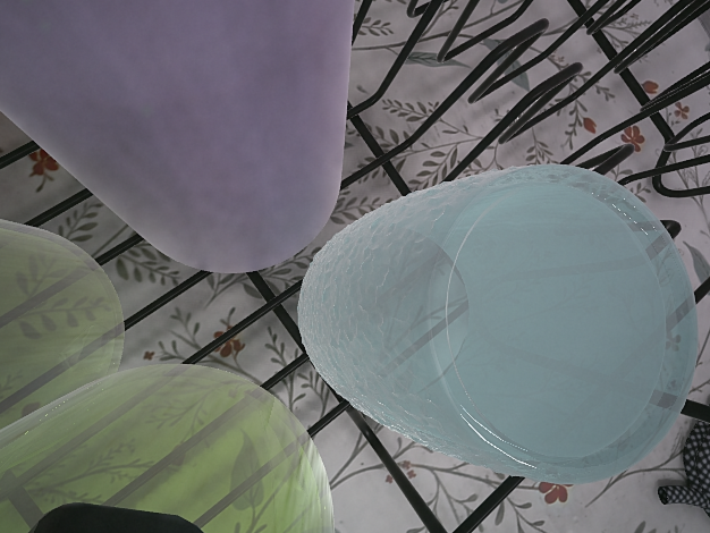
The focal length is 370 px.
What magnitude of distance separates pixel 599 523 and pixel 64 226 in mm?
300

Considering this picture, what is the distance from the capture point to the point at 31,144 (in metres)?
0.137

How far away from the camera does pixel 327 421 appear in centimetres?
14.5

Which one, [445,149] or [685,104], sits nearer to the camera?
[445,149]

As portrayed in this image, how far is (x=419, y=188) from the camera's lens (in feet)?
0.642

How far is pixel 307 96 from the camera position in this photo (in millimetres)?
63

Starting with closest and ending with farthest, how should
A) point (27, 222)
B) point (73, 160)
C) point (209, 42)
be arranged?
point (209, 42), point (73, 160), point (27, 222)

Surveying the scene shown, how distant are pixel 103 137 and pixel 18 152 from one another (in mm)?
124

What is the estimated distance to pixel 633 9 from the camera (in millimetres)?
240

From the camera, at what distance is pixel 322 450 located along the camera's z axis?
0.561 feet

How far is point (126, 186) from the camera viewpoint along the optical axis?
7.0 centimetres

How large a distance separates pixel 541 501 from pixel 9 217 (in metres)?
0.284

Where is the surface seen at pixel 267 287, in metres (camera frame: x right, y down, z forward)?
(-0.036, 0.009, 0.150)

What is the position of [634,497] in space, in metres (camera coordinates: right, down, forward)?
(0.151, 0.125, 0.198)

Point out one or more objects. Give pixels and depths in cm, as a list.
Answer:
- black dish rack [544,91]: 11.4 cm
- teal clear cup [451,343]: 5.6 cm

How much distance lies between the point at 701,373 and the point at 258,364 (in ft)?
0.833

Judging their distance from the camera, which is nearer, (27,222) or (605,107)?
(27,222)

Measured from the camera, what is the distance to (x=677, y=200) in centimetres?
22.8
